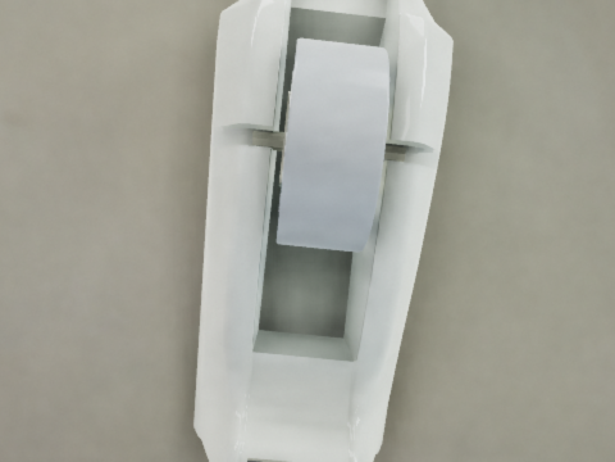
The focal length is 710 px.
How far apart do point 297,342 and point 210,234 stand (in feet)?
0.12

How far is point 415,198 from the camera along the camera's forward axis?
0.477 ft

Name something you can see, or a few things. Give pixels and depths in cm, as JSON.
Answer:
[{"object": "tape roll", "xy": [342, 136], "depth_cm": 12.9}]

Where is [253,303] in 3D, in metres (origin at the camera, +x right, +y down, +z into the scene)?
(-0.012, 0.015, 0.152)

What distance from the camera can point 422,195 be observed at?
15.1cm

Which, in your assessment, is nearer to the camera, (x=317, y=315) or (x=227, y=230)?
(x=227, y=230)

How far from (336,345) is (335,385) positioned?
14mm

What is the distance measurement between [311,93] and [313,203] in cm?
2.0

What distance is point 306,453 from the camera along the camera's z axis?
0.15 metres

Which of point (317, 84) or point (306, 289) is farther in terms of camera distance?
point (306, 289)

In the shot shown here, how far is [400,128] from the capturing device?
0.466ft

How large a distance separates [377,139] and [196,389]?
0.10 meters

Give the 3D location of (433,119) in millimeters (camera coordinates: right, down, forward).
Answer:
(26, -23, 149)

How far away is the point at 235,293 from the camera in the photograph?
0.494ft

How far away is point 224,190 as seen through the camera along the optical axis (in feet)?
0.49

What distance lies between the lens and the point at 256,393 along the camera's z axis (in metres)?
0.16

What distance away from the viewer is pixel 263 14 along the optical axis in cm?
14.4

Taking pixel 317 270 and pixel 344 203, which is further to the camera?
pixel 317 270
